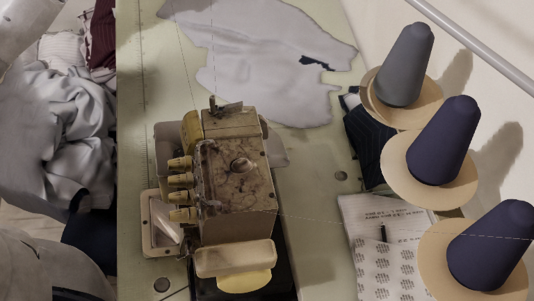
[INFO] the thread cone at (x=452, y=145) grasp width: 6.1 centimetres
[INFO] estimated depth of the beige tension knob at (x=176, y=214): 70.8 centimetres
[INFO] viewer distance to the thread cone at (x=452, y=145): 61.1 centimetres
